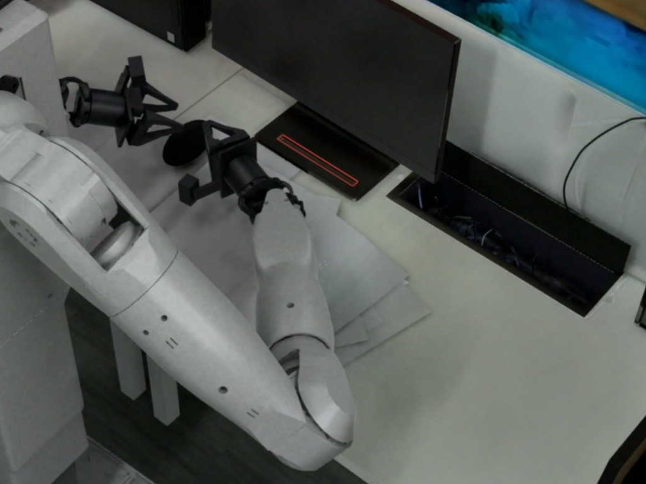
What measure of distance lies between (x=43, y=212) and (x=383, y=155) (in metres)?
0.925

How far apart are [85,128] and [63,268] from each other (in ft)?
2.758

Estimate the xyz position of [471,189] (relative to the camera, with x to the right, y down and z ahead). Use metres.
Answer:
(0.252, -0.089, 2.224)

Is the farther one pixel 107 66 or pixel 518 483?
pixel 107 66

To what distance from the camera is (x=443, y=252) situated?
2.127 m

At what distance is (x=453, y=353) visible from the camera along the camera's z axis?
78.52 inches

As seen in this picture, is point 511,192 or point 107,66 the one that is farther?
point 107,66

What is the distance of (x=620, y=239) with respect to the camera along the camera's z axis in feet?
6.753

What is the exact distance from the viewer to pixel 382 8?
6.306 ft

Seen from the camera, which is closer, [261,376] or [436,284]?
[261,376]

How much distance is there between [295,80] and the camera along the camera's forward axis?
216.4cm

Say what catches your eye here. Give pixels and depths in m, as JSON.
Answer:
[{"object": "white paper", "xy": [406, 310], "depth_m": 2.043}]

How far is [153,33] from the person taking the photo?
8.060 ft

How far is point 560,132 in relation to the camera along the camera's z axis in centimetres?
205.8

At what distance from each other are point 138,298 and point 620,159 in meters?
0.864

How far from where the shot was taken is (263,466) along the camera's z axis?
270.7cm

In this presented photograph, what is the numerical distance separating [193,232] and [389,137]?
35.2cm

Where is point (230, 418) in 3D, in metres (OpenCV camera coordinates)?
(-0.111, 0.212, 1.573)
